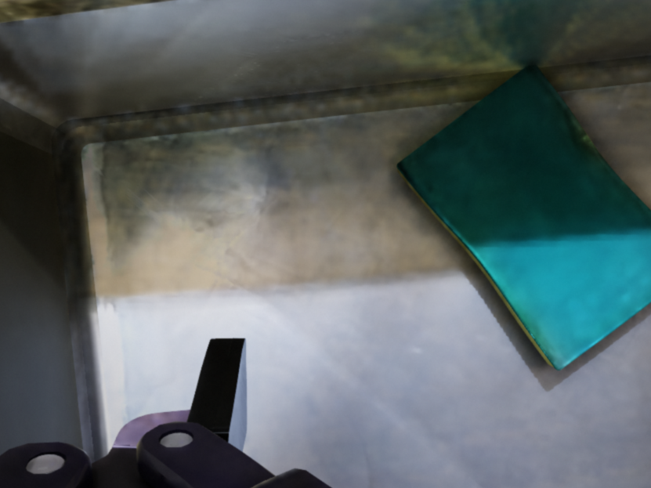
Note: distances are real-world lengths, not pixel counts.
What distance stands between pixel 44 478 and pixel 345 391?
0.251 meters

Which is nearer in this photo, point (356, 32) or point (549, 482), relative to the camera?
point (356, 32)

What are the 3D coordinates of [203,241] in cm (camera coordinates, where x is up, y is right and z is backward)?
(0.1, -5.7, -34.9)

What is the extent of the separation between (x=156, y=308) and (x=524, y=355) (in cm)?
17.1

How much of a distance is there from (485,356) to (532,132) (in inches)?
4.03

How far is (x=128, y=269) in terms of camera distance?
0.349 m

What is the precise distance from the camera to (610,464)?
1.115 ft

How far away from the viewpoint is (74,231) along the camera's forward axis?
1.144ft

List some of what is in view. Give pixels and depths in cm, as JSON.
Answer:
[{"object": "green sponge", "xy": [573, 258], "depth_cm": 32.3}]

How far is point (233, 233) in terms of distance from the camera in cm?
34.8

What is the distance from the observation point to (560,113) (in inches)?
12.89

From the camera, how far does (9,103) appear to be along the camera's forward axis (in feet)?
0.987

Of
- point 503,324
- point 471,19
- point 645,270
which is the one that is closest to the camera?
point 471,19

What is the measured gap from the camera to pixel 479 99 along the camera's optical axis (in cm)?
34.3

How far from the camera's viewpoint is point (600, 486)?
0.340 meters

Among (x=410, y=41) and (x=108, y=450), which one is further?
(x=108, y=450)

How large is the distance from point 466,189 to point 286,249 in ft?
0.283

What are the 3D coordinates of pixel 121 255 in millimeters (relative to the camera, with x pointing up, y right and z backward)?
(-6, -96, -349)
